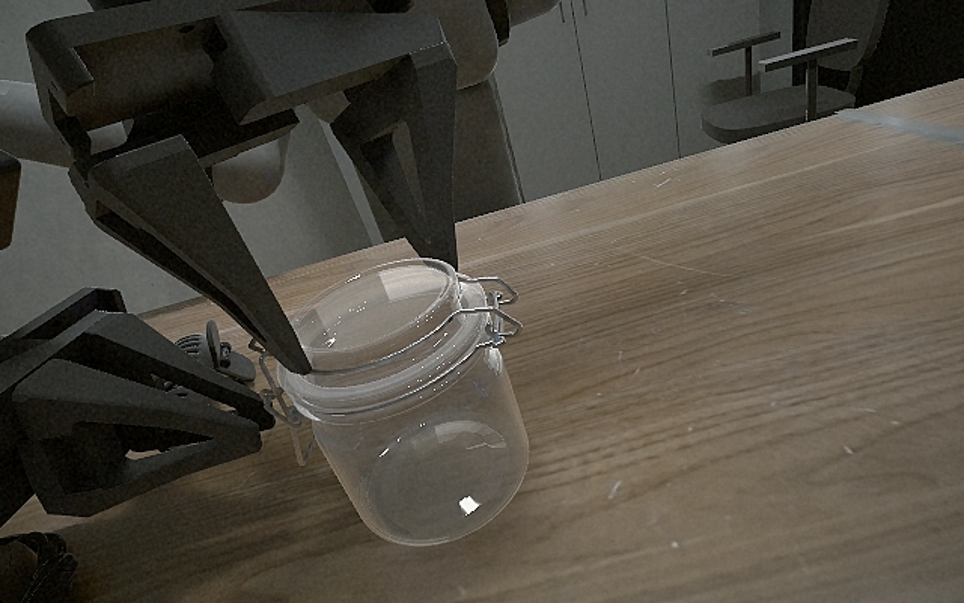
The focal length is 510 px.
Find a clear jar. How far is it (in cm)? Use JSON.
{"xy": [384, 404], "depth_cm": 15.8}
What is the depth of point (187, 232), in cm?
12.4
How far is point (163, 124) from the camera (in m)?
0.165
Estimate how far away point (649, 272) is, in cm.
32.6
